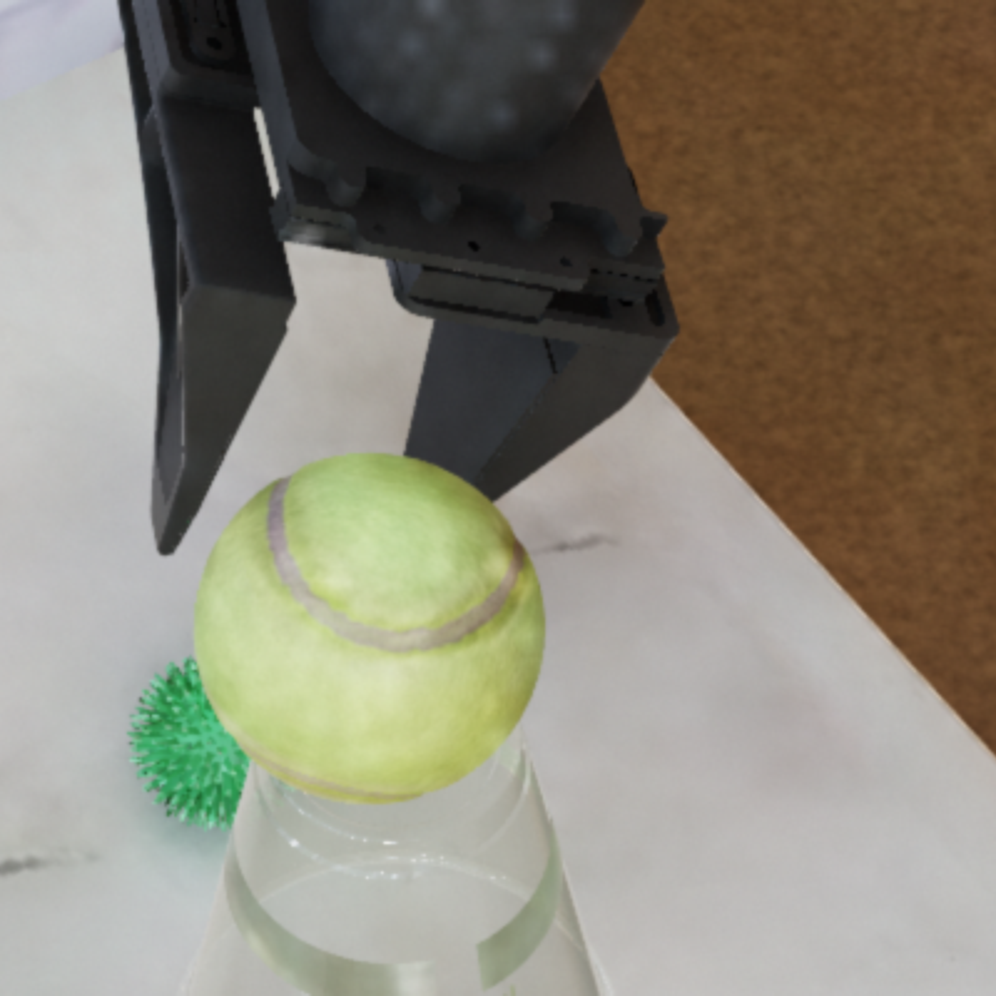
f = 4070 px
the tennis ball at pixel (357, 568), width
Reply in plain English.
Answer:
Around 6.3 cm across.
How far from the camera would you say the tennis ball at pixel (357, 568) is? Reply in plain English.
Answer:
Roughly 71.7 cm.
